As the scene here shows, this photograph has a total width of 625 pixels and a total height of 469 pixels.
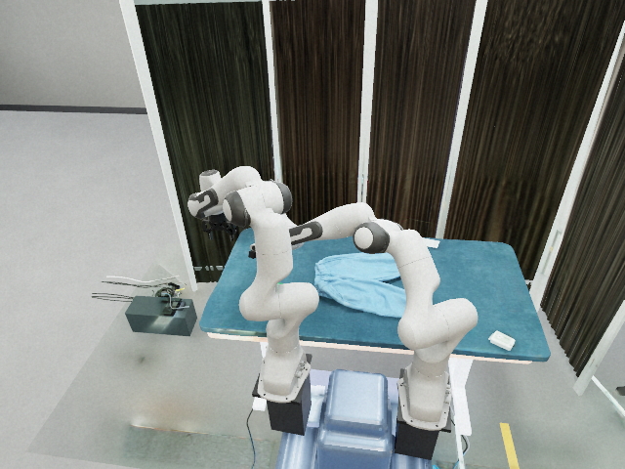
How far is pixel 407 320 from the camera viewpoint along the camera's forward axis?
49.11 inches

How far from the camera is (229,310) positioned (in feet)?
6.00

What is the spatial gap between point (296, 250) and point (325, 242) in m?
0.16

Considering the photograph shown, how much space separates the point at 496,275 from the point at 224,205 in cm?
132.2

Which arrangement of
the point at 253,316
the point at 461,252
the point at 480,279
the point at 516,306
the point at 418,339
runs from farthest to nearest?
1. the point at 461,252
2. the point at 480,279
3. the point at 516,306
4. the point at 253,316
5. the point at 418,339

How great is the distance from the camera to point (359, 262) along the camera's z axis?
6.672 feet

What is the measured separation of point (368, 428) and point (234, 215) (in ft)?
2.66

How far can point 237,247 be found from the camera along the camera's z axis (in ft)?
7.13

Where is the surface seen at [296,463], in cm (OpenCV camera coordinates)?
(-6.2, 88.5, 165.4)

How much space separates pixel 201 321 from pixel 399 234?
36.86 inches

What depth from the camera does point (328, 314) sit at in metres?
1.79

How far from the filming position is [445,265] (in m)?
2.02

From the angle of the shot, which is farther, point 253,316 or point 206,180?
point 206,180

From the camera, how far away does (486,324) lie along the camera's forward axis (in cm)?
172.3

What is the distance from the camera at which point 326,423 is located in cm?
142.2

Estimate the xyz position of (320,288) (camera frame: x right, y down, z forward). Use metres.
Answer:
(0.036, 0.233, 1.839)

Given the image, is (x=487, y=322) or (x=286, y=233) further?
(x=487, y=322)

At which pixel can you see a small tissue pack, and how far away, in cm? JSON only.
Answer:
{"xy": [497, 337], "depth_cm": 164.4}
